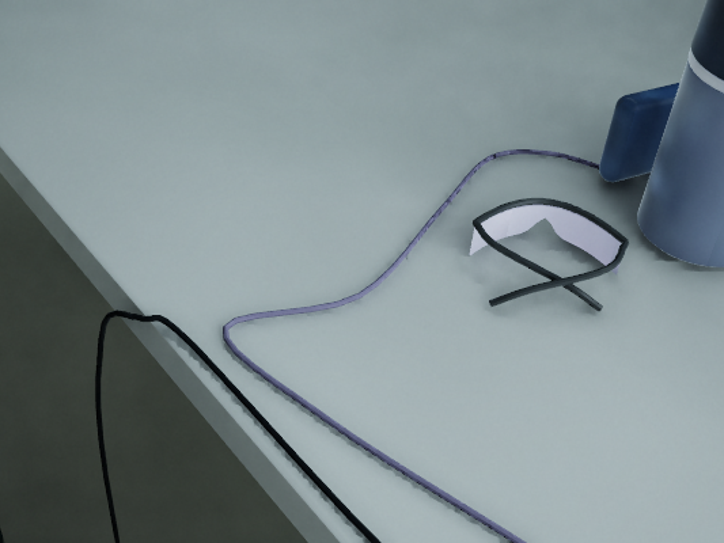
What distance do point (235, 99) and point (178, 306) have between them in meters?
0.21

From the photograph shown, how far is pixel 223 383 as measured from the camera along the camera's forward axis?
1.541 feet

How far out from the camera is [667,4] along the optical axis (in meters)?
0.86

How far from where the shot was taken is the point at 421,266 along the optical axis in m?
0.55

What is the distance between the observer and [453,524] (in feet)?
1.37

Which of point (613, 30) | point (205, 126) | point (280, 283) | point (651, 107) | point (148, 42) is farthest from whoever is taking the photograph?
point (613, 30)

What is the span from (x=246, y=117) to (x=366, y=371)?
24.5cm

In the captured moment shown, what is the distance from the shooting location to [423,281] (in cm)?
54.0

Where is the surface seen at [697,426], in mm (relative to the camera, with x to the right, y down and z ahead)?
(162, 75, 471)

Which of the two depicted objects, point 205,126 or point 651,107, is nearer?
point 651,107

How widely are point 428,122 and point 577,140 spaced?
4.04 inches

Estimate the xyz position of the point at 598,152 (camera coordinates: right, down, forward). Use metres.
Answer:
(0.159, -0.080, 0.659)

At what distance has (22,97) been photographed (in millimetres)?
656

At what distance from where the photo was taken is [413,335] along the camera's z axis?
506 millimetres

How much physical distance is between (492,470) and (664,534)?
7.8cm

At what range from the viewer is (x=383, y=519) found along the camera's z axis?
41.6 cm

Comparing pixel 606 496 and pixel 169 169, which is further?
pixel 169 169

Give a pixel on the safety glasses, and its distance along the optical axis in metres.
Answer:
(601, 234), 0.557 metres
